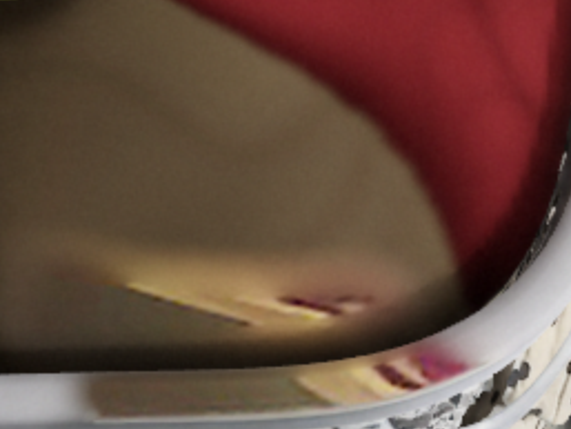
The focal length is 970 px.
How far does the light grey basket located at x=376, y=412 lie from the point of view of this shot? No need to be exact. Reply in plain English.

About 17 centimeters.

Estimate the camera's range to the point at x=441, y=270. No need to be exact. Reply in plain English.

The depth is 18 centimeters.

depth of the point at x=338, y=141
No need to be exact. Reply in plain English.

It's 17 centimeters away.

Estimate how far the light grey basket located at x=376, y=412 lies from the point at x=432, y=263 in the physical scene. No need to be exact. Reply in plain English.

That's roughly 3 centimeters.

